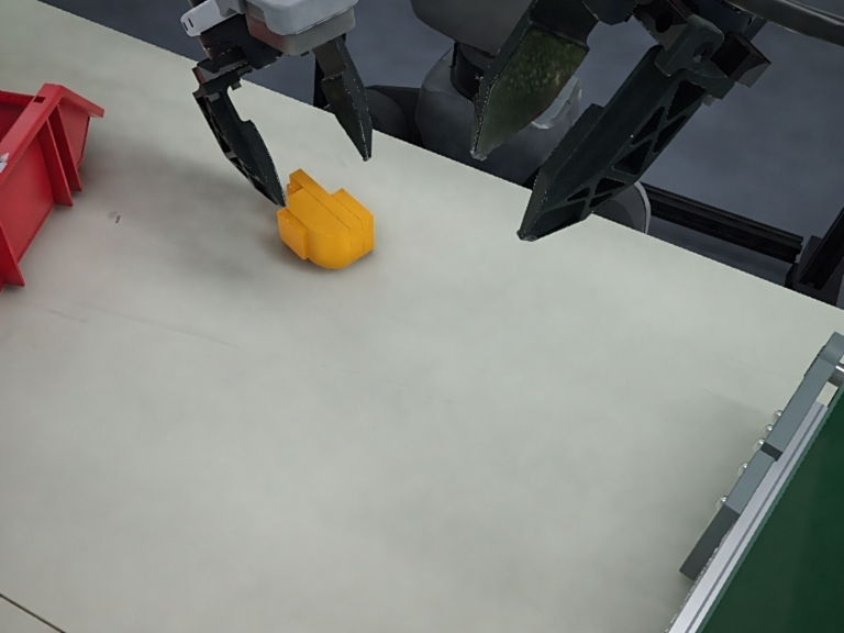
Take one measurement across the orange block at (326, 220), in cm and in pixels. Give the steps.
True size ~ 4.8 cm
Edges: (309, 258), (342, 188)
Apparent size = sqrt((342 - 309)**2 + (258 - 188)**2) = 77 px
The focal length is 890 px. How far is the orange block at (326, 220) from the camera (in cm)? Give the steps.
Distance from the camera = focal length * true size / apparent size = 890 * 4.8 / 77 = 55.5 cm
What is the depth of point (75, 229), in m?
0.562
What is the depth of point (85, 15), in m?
2.099
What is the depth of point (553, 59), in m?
0.303
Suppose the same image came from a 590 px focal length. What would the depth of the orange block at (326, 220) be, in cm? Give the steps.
Distance from the camera = focal length * true size / apparent size = 590 * 4.8 / 77 = 36.8 cm
